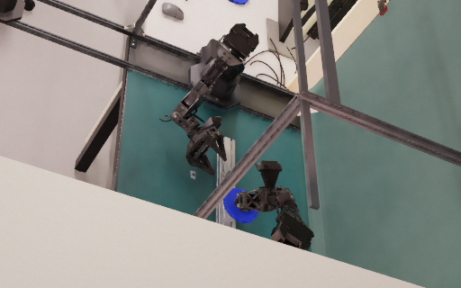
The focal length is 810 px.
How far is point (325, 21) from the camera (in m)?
1.655
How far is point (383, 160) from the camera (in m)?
2.529
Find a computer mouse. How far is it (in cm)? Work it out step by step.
Pixel: (172, 7)
Edge pixels: (162, 6), (183, 14)
Apparent size = √((183 - 162)² + (14 - 6)²) = 22 px
Actual size ≈ 9.2 cm
Distance = focal length · actual size / apparent size = 810 · 9.2 / 22 = 338.7 cm
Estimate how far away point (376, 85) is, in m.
2.709
